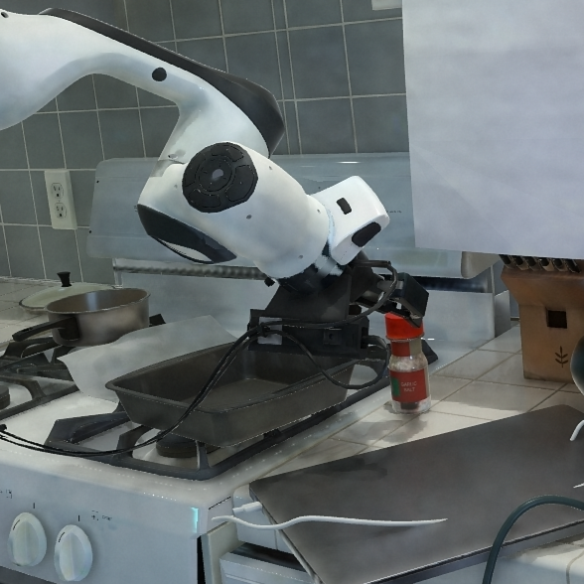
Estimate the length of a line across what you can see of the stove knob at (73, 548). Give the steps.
Actual size ≈ 5.6 cm
Edges: (73, 525), (73, 581)
Size in pixels = 581 − 525 = 56 px
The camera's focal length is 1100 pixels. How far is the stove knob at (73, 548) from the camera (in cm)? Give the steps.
Distance from the camera = focal length × actual size ÷ size in pixels = 1100 × 5.6 ÷ 56 = 110.0 cm
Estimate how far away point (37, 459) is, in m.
1.224
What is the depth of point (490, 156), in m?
1.164
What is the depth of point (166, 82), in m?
1.032
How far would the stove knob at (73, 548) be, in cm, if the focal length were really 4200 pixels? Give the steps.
Distance from the camera = focal length × actual size ÷ size in pixels = 4200 × 5.6 ÷ 56 = 420.0 cm
